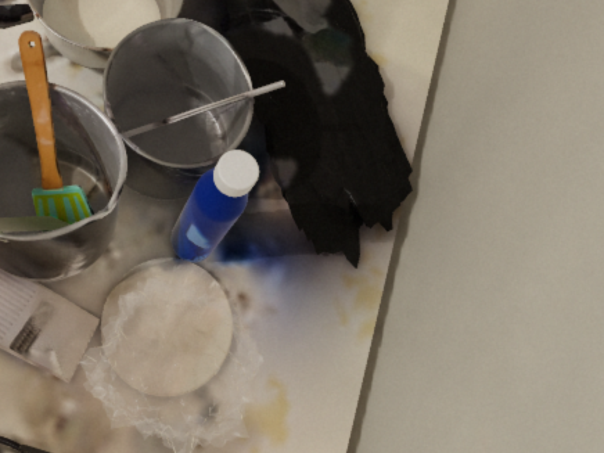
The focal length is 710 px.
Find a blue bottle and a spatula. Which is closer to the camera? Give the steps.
Blue bottle: pixel (227, 180), depth ~ 61.7 cm
Spatula: pixel (35, 69), depth ~ 69.3 cm
Depths: 61.7 < 69.3
Closer: blue bottle
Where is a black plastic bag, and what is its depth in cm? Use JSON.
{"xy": [316, 140], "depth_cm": 89.5}
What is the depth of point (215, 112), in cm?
89.1
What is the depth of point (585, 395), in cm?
48.0
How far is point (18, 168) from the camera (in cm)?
81.3
